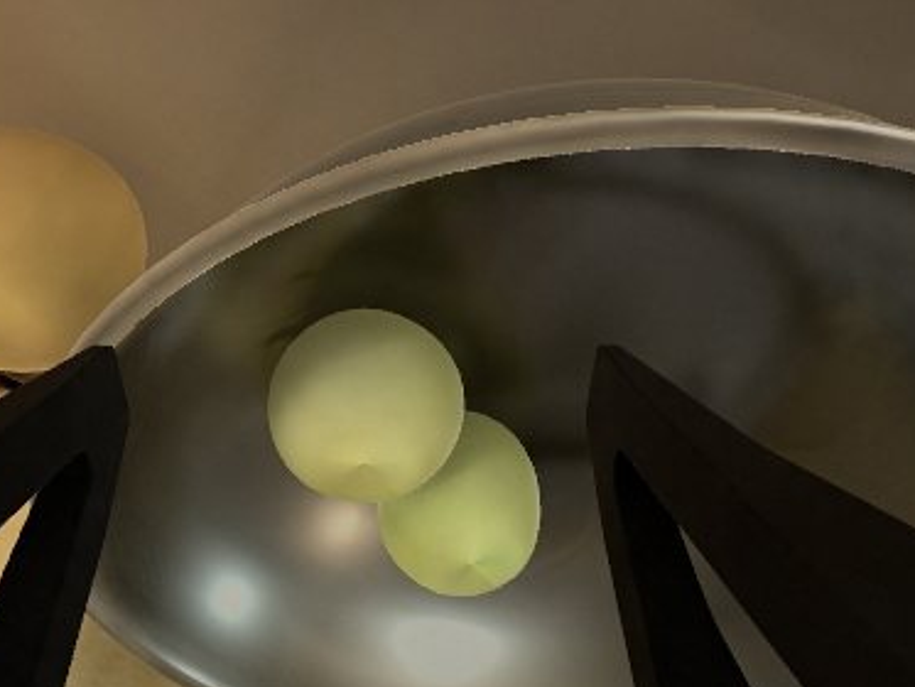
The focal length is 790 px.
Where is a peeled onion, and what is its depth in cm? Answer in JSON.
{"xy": [386, 386], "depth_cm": 21.0}
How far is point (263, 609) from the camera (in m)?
0.270
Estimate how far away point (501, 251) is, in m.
0.228
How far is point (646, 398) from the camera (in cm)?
8.9
